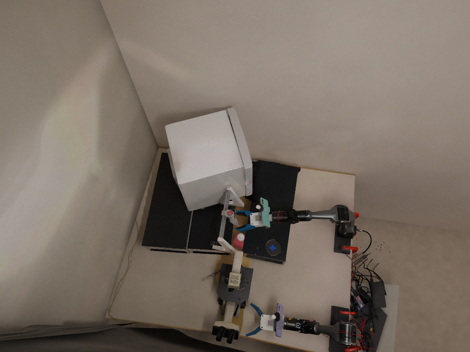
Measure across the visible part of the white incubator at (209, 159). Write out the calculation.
Real size: about 41.2 cm
Opposite edges: (171, 169), (248, 149)
Apparent size = sqrt((248 - 171)^2 + (169 - 149)^2) = 80 px
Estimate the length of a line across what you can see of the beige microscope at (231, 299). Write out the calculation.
Real size: about 40.5 cm
Opposite edges: (225, 337), (239, 251)
Apparent size = sqrt((239 - 225)^2 + (337 - 251)^2) = 87 px
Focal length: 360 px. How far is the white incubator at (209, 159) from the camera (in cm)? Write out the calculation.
Depth = focal length * real size / apparent size = 360 * 41.2 / 80 = 185.4 cm
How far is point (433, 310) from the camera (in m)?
2.730
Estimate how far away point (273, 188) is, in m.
2.169
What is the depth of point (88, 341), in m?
1.346
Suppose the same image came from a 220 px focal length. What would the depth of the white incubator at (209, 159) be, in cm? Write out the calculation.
Depth = focal length * real size / apparent size = 220 * 41.2 / 80 = 113.3 cm
